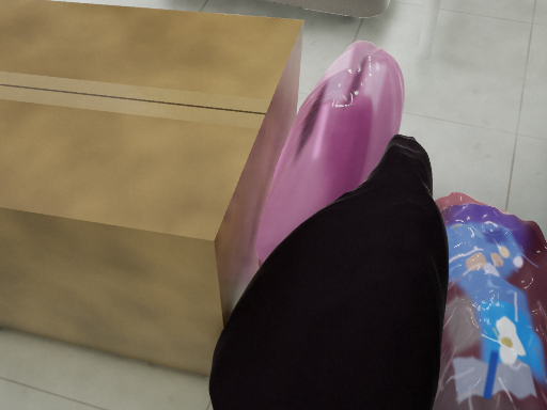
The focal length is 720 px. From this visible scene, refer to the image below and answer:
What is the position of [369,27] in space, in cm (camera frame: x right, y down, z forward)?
(18.7, -34.8, 139.9)

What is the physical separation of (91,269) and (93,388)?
8.07 inches

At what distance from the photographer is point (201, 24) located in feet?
3.063

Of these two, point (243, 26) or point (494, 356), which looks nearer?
point (494, 356)

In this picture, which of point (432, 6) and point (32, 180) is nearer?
point (32, 180)

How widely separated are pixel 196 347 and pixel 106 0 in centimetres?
89.1

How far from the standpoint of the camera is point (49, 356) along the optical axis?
37.17 inches

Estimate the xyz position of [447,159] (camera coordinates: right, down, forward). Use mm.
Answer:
(282, -74, 1162)

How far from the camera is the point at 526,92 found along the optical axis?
1264 mm

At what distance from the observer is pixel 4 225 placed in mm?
770

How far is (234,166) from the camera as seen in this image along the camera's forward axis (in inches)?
29.64

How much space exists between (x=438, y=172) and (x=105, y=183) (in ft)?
1.933

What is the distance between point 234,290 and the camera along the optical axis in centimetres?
82.9

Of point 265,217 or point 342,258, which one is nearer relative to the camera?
point 342,258

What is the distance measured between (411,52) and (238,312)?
2.422 feet

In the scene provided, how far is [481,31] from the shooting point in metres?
1.382

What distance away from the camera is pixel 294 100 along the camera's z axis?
3.170 ft

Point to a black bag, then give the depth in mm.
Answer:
[363, 264], 800 mm
